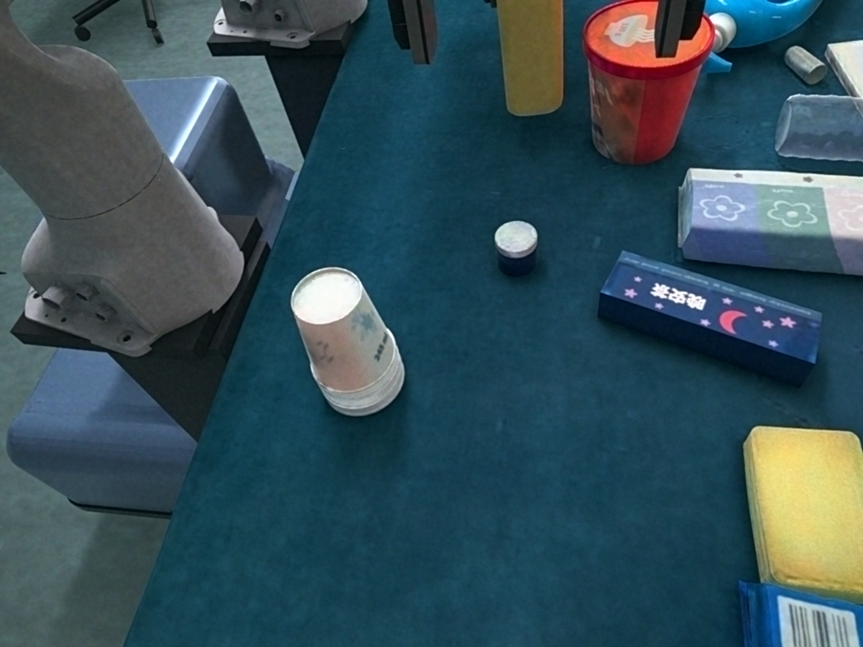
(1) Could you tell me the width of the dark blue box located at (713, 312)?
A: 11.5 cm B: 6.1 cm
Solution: B: 6.1 cm
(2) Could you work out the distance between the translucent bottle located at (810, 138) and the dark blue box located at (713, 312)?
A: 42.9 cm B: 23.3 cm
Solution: B: 23.3 cm
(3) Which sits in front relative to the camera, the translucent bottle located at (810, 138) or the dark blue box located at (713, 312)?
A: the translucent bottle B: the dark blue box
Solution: B: the dark blue box
